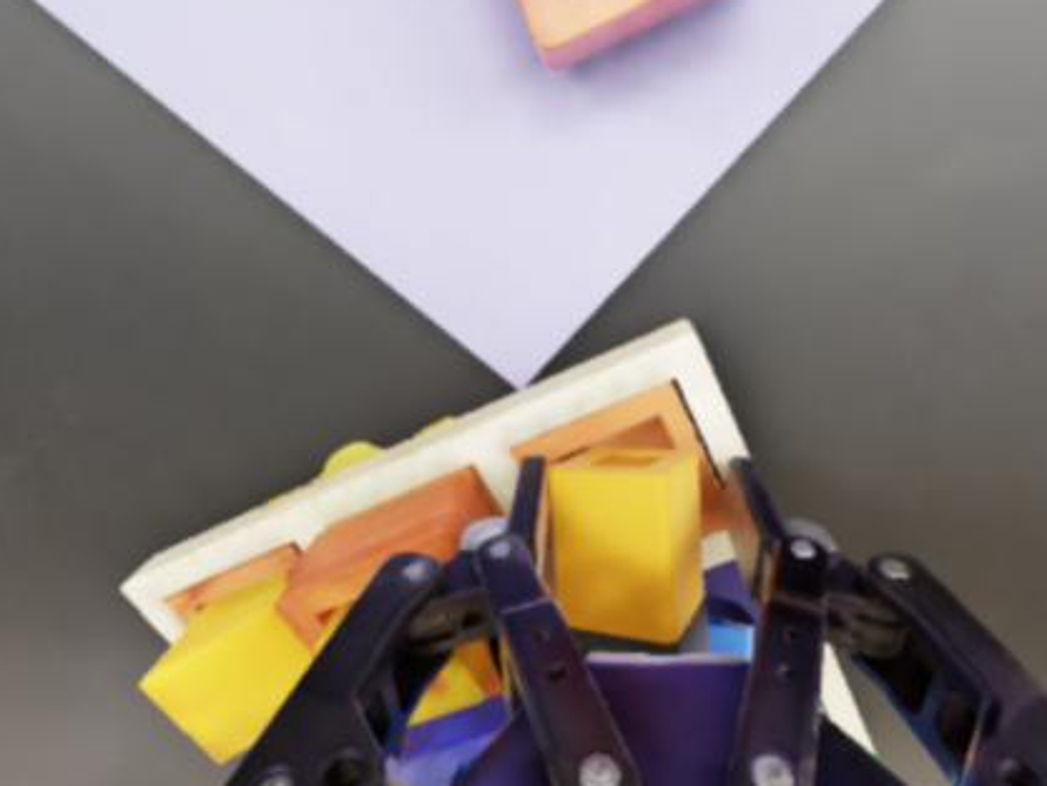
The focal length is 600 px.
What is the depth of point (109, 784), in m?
0.26
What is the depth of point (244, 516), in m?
0.21
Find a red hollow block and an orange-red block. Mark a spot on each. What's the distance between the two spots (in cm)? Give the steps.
Red hollow block: at (598, 3), depth ~ 12.1 cm
Orange-red block: at (460, 485), depth ~ 17.9 cm
Gap in the image plane ~ 11.5 cm
Depth gap = 17.9 - 12.1 = 5.8 cm
Distance = sqrt(gap in the image plane**2 + depth gap**2) = sqrt(11.5**2 + 5.8**2) = 12.9 cm
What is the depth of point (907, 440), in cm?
20.0
